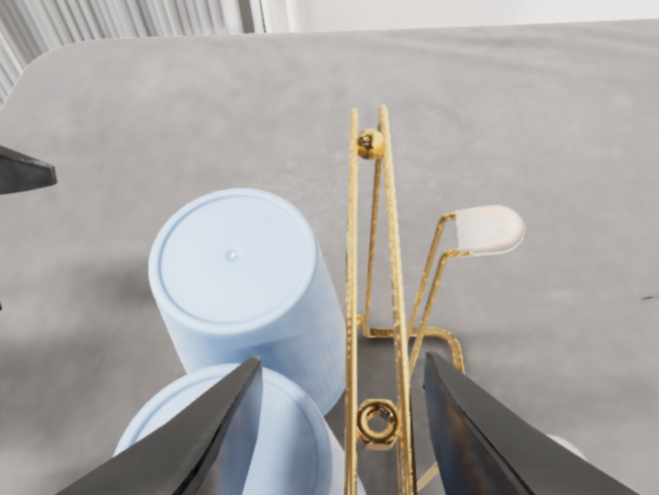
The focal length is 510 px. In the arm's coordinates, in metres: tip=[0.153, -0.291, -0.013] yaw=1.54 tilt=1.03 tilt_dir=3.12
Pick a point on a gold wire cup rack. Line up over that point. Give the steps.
Gold wire cup rack: at (496, 224)
Going straight down, the gripper lands at: (349, 463)
Gap right in the image ≈ 0.054 m
Gap up in the image ≈ 0.065 m
Image right, in the arm's axes = (cos(yaw), sin(yaw)) = (cos(1.54), sin(1.54)) = (0.031, 1.000)
Image up, in the arm's axes = (-sin(yaw), cos(yaw)) = (-1.000, 0.031)
Move = gap right × image right + gap up × image up = 0.054 × (0.031, 1.000) + 0.065 × (-1.000, 0.031) = (-0.063, 0.056) m
Goal = tip + move = (0.153, -0.291) + (-0.063, 0.056) = (0.090, -0.235) m
Length of the move = √((-0.063)² + 0.056²) = 0.084 m
Lined up already (within 0.02 m)? 0.084 ≥ 0.02, so no
